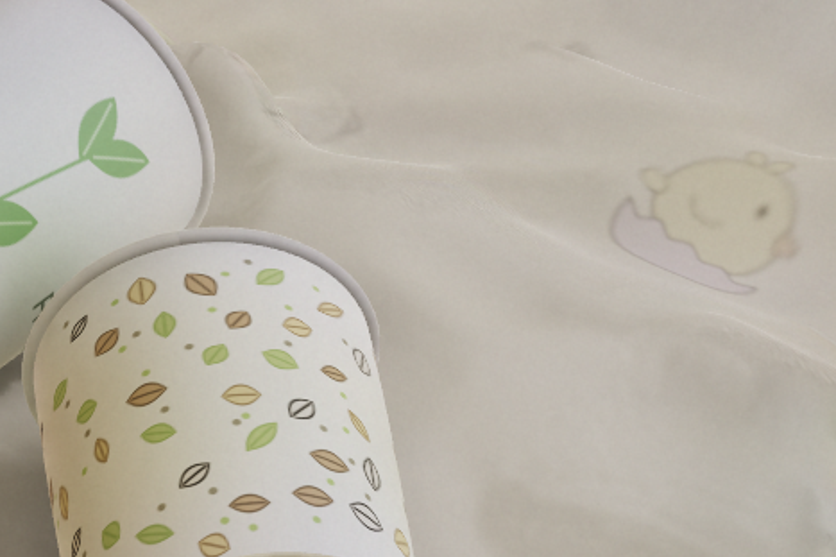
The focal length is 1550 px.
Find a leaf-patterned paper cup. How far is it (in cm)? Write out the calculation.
Pixel: (233, 518)
Opposite edges: (55, 525), (397, 471)
Span in pixels = sqrt((397 - 55)**2 + (525 - 471)**2) = 346 px
Actual span ~ 5.6 cm
Distance from the camera = focal length * actual span / span in pixels = 1550 * 5.6 / 346 = 25.1 cm
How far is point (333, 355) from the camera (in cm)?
26.2
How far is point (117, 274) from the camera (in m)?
0.27
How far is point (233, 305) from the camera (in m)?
0.26
